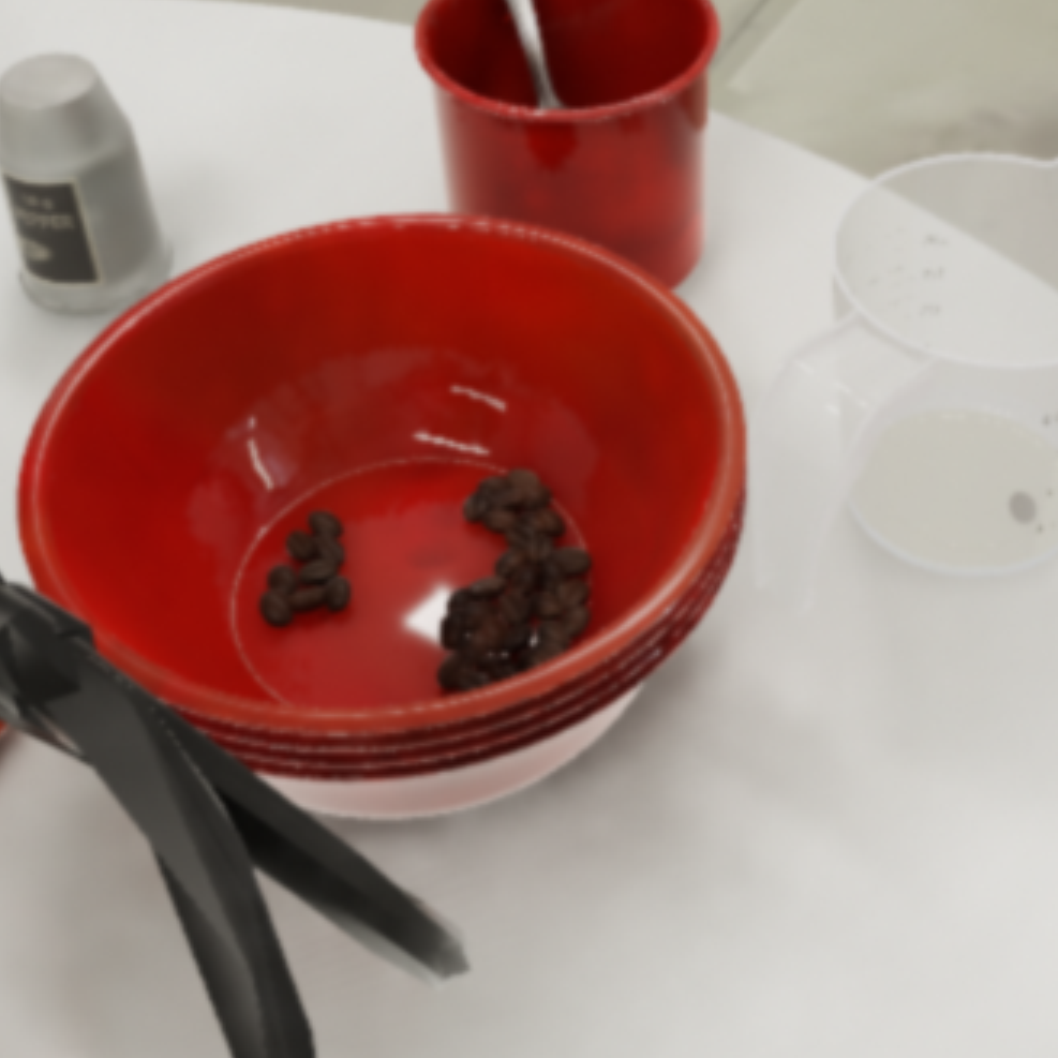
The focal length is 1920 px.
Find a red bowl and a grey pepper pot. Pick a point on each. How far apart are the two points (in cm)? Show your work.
Red bowl: pixel (239, 413), depth ~ 48.9 cm
Grey pepper pot: pixel (40, 117), depth ~ 53.3 cm
Gap in the image plane ~ 10.4 cm
Depth gap = 53.3 - 48.9 = 4.4 cm
Total distance = sqrt(gap in the image plane**2 + depth gap**2) = sqrt(10.4**2 + 4.4**2) = 11.3 cm
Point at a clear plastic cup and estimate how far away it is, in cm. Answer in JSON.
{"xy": [927, 387], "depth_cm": 44.8}
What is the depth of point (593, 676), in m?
0.396
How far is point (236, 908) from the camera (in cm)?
12.5
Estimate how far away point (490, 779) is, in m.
0.420
